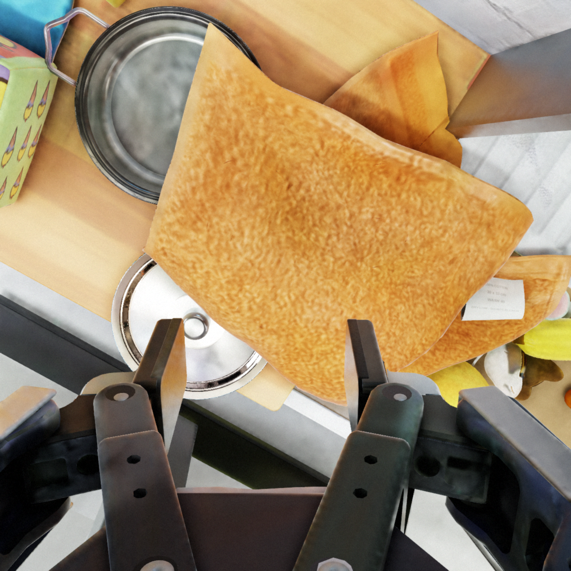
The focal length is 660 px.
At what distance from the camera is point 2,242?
0.383 m

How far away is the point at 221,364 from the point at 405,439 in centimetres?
28.3

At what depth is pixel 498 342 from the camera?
427mm

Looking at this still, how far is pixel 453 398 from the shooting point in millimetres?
451

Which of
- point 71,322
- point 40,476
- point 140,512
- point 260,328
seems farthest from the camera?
point 71,322

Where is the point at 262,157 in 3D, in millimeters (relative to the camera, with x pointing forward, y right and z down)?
(336, -12, -65)

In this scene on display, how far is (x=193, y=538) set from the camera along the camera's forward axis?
0.354ft

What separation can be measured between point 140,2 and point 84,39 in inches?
1.45

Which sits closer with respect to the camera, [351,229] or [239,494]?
[239,494]

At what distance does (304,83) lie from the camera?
0.371 m

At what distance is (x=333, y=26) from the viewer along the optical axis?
0.364m

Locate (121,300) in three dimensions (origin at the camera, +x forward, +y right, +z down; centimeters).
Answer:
(39.1, -9.7, 0.9)

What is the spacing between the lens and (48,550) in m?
1.073

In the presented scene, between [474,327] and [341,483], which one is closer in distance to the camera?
[341,483]

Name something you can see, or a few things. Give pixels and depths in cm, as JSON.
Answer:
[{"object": "orange cloth", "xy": [349, 229], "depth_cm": 35.3}]

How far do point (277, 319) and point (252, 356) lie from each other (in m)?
0.051

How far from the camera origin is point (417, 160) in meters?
0.339

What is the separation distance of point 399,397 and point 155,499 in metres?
0.059
